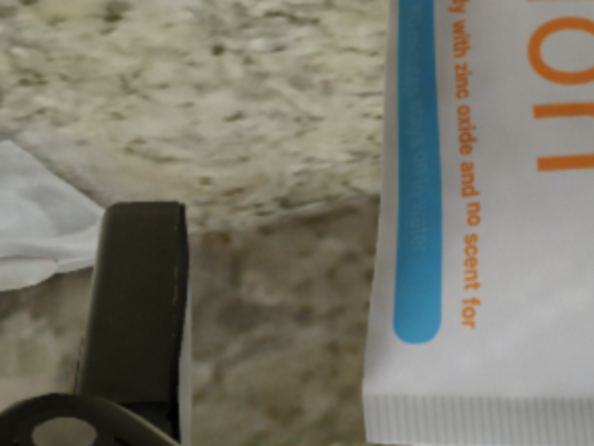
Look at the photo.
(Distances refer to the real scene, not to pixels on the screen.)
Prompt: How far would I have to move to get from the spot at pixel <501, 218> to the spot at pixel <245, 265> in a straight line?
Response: about 377 millimeters

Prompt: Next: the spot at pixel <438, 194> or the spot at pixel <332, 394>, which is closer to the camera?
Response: the spot at pixel <438, 194>

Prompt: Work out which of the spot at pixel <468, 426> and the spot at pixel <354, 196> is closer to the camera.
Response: the spot at pixel <468, 426>

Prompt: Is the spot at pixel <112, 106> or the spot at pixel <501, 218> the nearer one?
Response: the spot at pixel <501, 218>

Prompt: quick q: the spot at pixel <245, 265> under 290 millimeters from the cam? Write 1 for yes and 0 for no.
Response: 0

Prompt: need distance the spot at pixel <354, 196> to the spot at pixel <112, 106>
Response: about 94 millimeters

